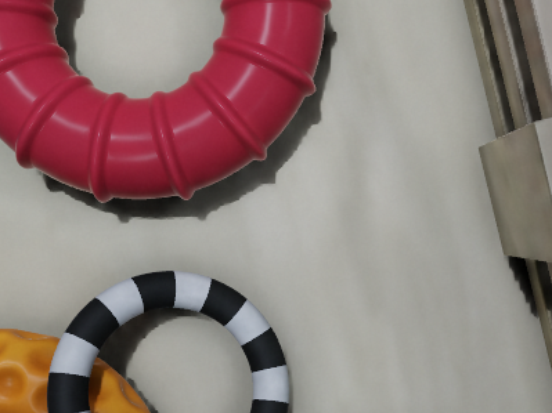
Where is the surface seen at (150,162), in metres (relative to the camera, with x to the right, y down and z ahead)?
(-0.030, -0.010, 0.180)

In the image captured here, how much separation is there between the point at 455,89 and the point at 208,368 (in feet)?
0.332

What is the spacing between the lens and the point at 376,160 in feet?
0.667

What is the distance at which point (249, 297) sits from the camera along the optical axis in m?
0.203

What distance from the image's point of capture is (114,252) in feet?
0.672

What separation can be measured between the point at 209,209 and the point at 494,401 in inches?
3.70

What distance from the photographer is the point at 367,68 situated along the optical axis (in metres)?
0.204

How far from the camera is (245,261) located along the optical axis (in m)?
0.204

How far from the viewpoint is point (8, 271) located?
0.206 metres

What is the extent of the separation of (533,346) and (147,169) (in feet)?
0.371

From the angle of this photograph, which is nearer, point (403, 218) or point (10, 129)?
point (10, 129)

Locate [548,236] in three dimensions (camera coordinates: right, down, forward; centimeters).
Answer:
(5.9, 0.7, 16.0)

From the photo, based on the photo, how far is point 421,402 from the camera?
201 mm

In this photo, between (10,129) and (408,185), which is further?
(408,185)

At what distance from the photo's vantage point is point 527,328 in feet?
0.659

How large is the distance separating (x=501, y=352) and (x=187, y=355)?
8.6 cm
